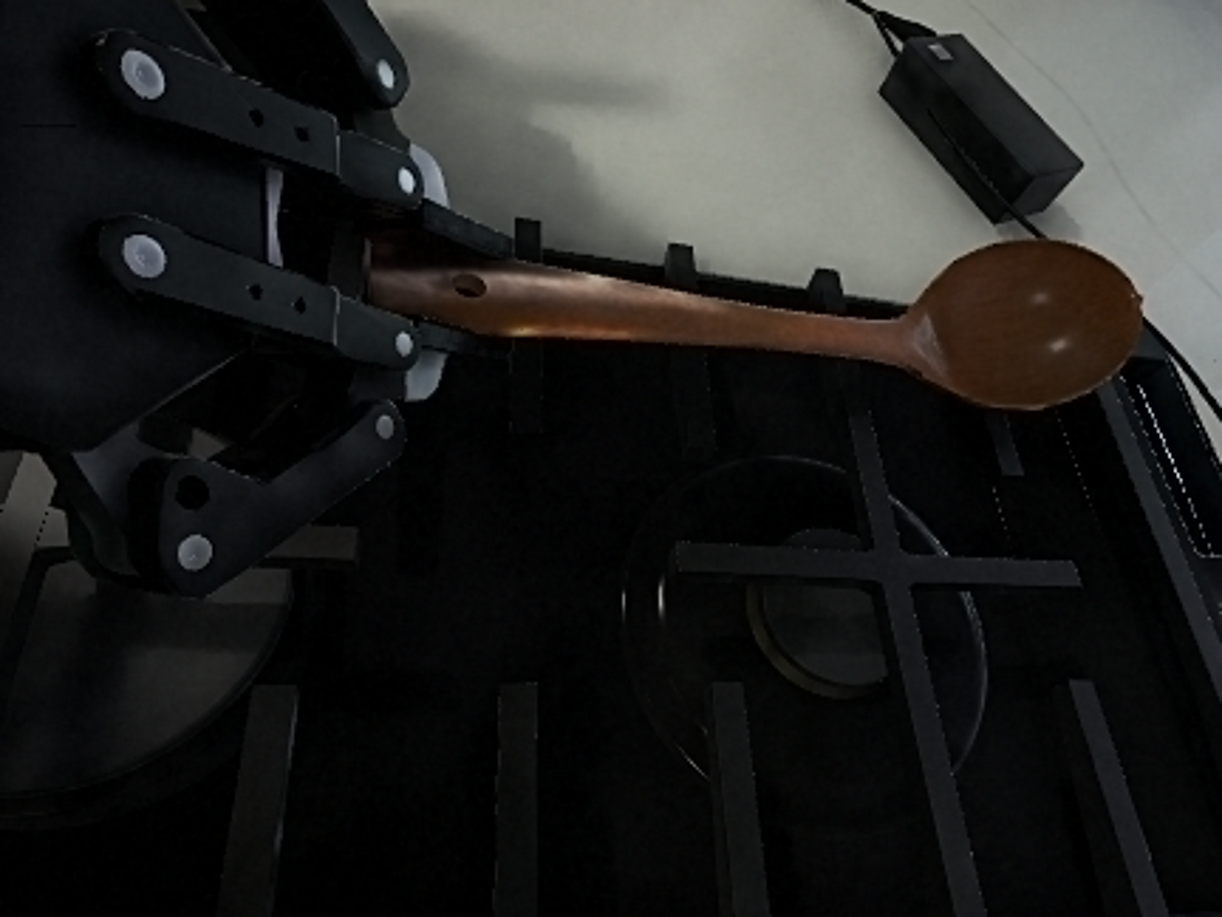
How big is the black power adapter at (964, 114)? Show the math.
Real size ≈ 11.7 cm
Opposite edges: (902, 49), (1049, 204)
Apparent size = √((1049 - 902)² + (204 - 49)²) = 214 px
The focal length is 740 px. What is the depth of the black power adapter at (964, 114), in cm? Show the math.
Distance = focal length · real size / apparent size = 740 · 11.7 / 214 = 40.5 cm
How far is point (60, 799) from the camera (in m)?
0.186
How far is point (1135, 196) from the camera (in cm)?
45.6
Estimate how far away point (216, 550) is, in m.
0.127
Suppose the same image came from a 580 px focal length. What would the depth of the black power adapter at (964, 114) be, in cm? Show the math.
Distance = focal length · real size / apparent size = 580 · 11.7 / 214 = 31.7 cm
